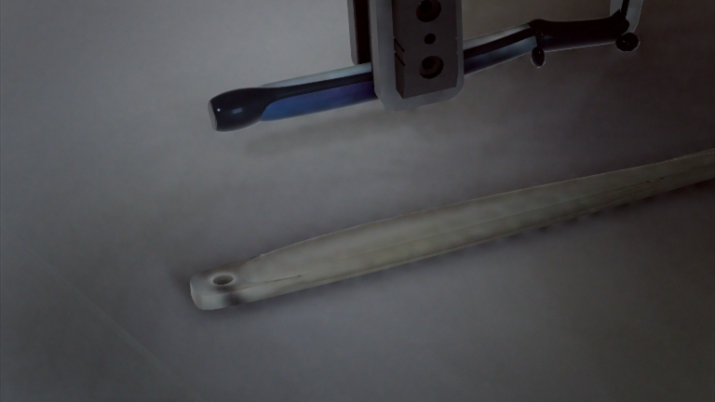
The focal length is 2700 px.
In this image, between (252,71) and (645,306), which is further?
(252,71)

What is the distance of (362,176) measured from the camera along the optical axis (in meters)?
0.672

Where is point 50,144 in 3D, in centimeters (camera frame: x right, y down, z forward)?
(-7.9, -1.5, 69.5)

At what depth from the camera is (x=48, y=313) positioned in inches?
24.85

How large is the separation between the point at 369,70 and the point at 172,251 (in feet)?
0.227

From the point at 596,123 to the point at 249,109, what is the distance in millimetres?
90

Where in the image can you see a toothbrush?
[477, 218]

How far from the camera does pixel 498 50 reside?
0.681 meters

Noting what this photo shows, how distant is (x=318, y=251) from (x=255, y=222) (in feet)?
0.113

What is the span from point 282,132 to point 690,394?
15.1 centimetres

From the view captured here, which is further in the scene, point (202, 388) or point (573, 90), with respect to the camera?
point (573, 90)

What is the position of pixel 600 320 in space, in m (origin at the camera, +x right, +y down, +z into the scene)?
(0.055, 0.027, 0.614)

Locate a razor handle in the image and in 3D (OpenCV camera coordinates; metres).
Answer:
[319, 87], at (-0.009, -0.028, 0.668)

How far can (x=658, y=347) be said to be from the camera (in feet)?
1.981

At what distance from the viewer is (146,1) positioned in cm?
75.6

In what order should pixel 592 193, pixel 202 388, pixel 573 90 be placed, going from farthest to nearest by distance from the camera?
pixel 573 90, pixel 592 193, pixel 202 388

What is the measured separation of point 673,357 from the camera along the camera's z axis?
600 millimetres

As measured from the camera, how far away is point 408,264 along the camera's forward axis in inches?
25.12

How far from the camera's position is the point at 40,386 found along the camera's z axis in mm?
607
